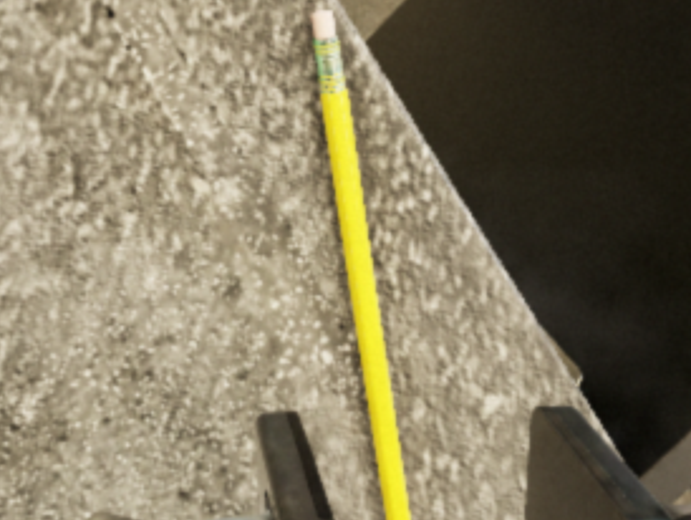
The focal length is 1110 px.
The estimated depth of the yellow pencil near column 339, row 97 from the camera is 32.8 cm.
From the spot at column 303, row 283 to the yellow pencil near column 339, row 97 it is 6.2 cm.
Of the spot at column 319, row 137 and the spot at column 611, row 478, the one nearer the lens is the spot at column 611, row 478.
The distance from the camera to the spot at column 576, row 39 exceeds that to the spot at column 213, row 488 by 38.4 cm.
